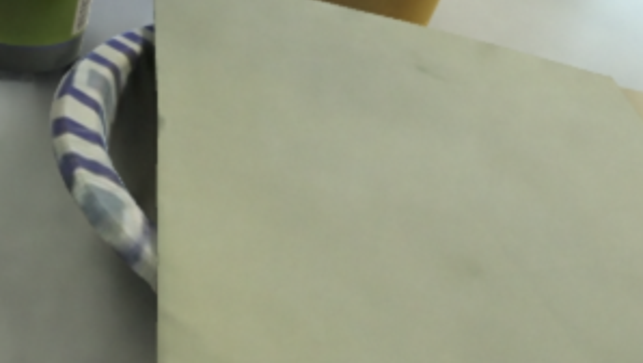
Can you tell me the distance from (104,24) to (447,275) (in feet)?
0.596

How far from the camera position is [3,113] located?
11.57 inches

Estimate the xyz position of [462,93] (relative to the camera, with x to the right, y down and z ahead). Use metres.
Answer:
(0.045, -0.028, 0.316)

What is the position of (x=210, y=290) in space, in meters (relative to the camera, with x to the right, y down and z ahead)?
(-0.023, 0.022, 0.206)

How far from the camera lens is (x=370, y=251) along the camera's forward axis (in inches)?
9.11

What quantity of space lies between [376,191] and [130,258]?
69 millimetres

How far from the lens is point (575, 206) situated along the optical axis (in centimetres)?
28.3

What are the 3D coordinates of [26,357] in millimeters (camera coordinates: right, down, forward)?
(-66, 39, 225)

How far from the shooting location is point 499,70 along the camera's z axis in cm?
34.1

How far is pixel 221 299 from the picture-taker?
20.5cm

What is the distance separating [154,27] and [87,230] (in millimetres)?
61

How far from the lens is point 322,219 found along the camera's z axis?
0.235 metres

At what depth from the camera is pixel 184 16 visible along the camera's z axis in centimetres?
29.3

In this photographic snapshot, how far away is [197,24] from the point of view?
0.955 ft

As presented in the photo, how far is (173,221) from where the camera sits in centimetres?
21.8
